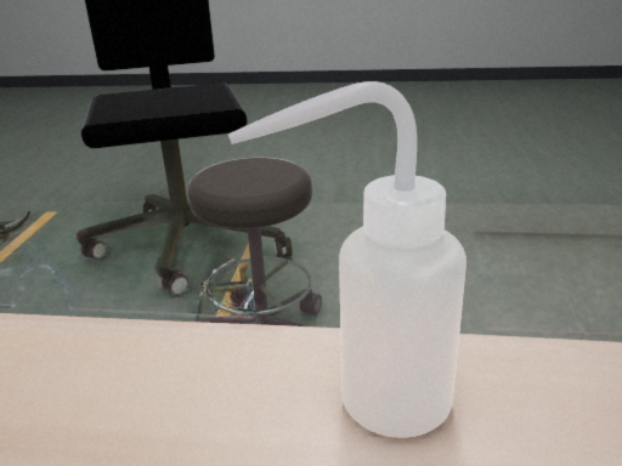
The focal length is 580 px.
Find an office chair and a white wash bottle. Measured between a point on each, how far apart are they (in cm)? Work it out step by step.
Office chair: pixel (134, 117), depth: about 161.2 cm
White wash bottle: pixel (395, 398), depth: about 24.1 cm
Offset in the image plane: about 65.0 cm
Depth offset = 161.2 - 24.1 = 137.1 cm
Straight-line distance = sqrt(offset in the image plane^2 + depth offset^2) = sqrt(65.0^2 + 137.1^2) = 151.7 cm
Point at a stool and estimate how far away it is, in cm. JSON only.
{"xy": [238, 205], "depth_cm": 119.5}
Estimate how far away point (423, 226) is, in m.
0.216
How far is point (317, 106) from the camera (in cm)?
20.4
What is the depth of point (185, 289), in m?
1.733
